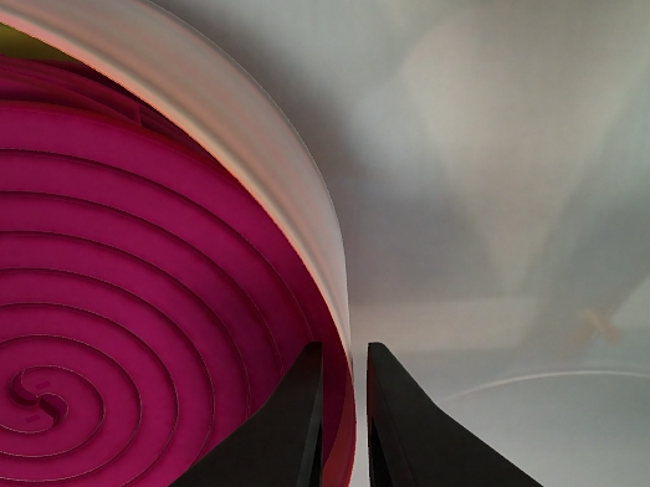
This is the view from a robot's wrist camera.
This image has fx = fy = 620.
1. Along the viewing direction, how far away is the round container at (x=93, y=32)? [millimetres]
The camera is 93 millimetres from the round container at (x=93, y=32).
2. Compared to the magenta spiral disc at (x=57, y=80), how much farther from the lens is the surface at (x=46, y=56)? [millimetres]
Something like 21 millimetres.
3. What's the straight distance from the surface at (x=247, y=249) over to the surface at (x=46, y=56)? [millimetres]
Just about 63 millimetres.
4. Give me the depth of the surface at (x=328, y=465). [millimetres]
That's 137 millimetres.
